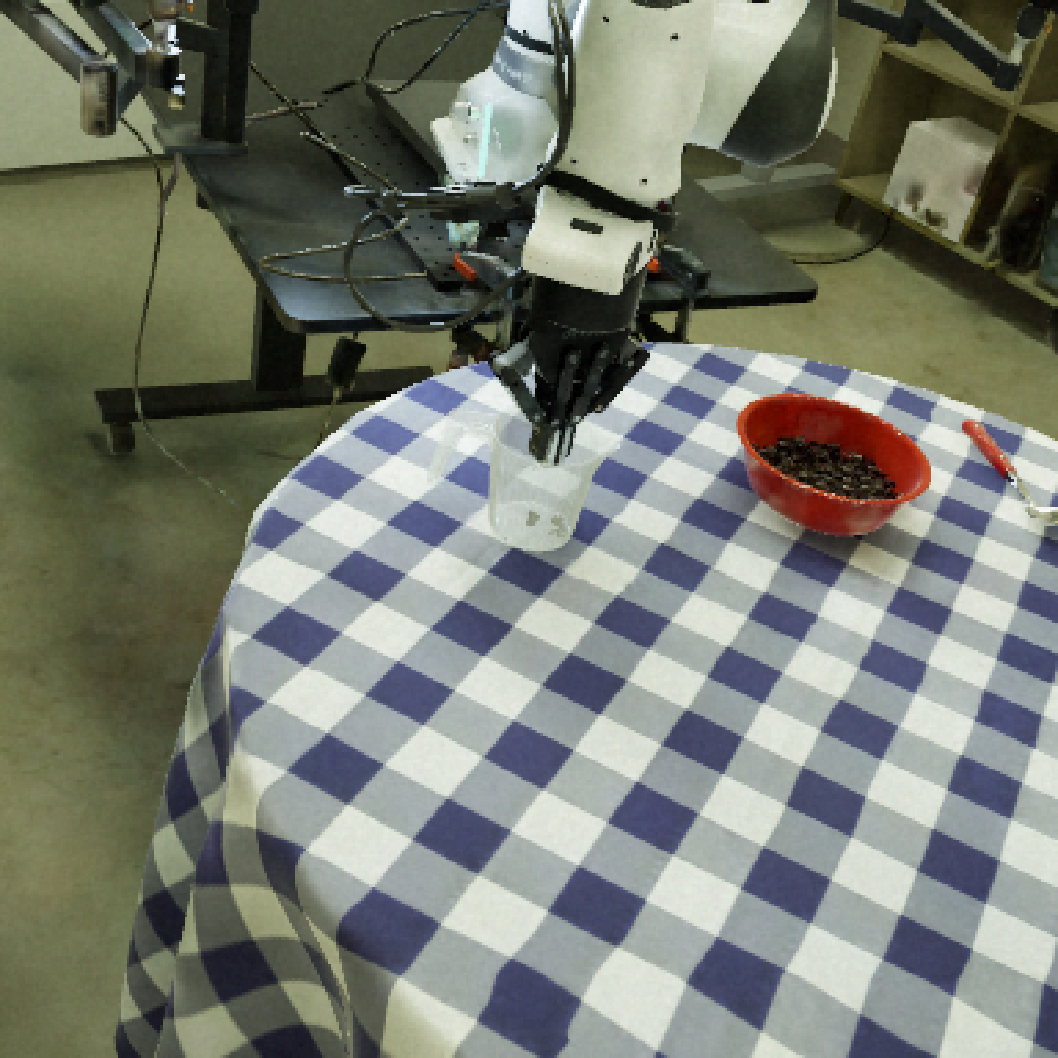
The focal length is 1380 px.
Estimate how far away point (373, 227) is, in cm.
141.1
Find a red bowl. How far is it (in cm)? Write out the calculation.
Pixel: (808, 411)
Endpoints: (736, 420), (906, 505)
Apparent size = sqrt((906 - 736)^2 + (505 - 420)^2) = 190 px
True size: about 15.3 cm
Depth = focal length * true size / apparent size = 1380 * 15.3 / 190 = 111.1 cm
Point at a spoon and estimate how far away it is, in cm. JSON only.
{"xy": [971, 425], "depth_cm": 129.9}
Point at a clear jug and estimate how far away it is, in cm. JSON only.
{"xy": [538, 513], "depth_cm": 99.8}
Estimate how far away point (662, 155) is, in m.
0.856
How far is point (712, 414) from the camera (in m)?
1.246
